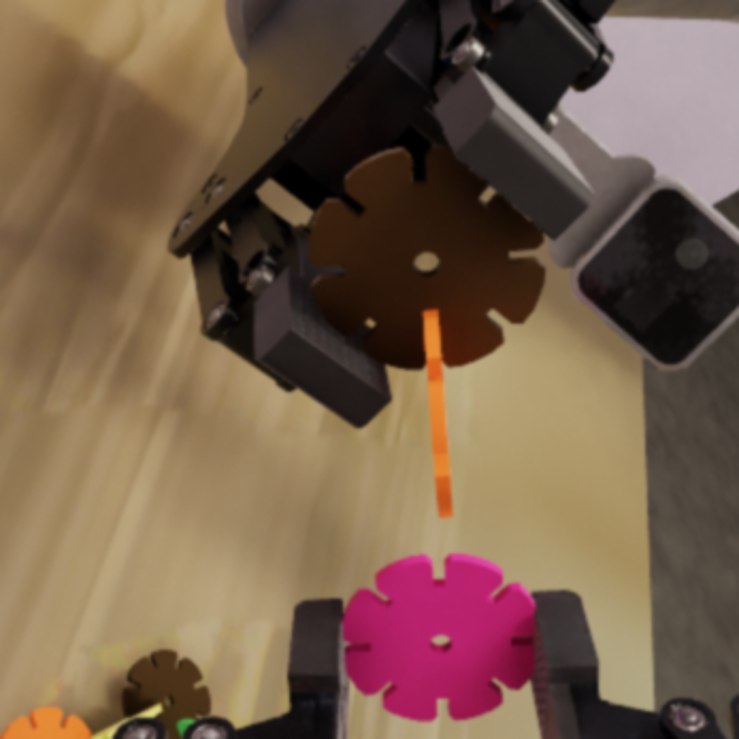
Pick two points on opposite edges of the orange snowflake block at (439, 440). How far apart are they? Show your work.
Physical size ≈ 3.0 cm
Opposite edges: (430, 310), (445, 517)
Size in pixels = √((445 - 430)² + (517 - 310)²) = 208 px
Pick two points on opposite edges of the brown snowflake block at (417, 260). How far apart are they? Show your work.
Physical size ≈ 2.8 cm
Opposite edges: (362, 209), (504, 341)
Size in pixels = √((504 - 362)² + (341 - 209)²) = 194 px
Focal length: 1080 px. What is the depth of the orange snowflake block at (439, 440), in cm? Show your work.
Depth = focal length × physical size / size in pixels = 1080 × 3.0 / 208 = 15.6 cm
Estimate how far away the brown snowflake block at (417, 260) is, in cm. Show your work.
Depth = focal length × physical size / size in pixels = 1080 × 2.8 / 194 = 15.6 cm
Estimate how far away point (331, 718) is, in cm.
15.6
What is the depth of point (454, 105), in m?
0.14
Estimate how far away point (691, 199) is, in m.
0.29
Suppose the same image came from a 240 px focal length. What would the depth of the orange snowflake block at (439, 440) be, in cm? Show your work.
Depth = focal length × physical size / size in pixels = 240 × 3.0 / 208 = 3.5 cm
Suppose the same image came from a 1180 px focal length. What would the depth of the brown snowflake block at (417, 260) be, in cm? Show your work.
Depth = focal length × physical size / size in pixels = 1180 × 2.8 / 194 = 17.0 cm
